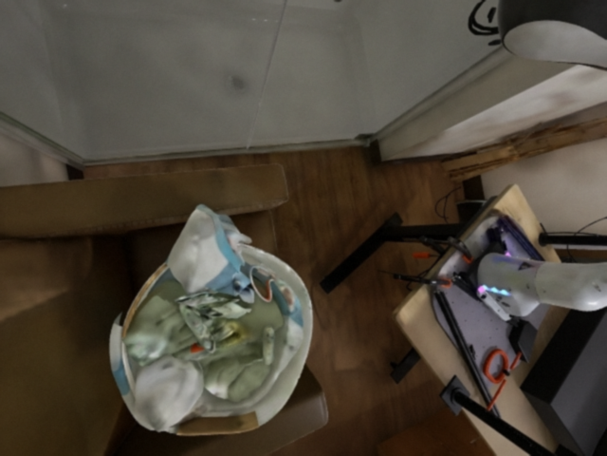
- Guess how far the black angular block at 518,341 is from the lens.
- 81.2 cm.
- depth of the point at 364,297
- 156.4 cm.
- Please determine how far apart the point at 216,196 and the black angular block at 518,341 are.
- 105.2 cm.
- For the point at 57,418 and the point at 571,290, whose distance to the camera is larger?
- The point at 571,290.
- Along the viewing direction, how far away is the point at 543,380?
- 83.7 cm.
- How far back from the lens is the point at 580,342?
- 85.7 cm.
